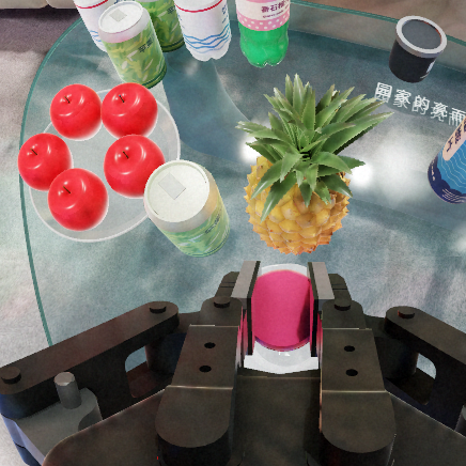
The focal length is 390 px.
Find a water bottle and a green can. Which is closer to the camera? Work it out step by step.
Water bottle: at (210, 37), depth ≈ 46.1 cm
Green can: at (186, 206), depth ≈ 31.3 cm
Comparison: 31.3 < 46.1
Closer: green can
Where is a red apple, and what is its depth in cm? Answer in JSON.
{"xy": [133, 110], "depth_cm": 40.0}
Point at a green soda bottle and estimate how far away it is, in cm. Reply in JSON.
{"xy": [266, 13], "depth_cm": 40.7}
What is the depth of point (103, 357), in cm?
8.0
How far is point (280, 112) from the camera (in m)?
0.234
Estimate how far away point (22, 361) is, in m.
0.070
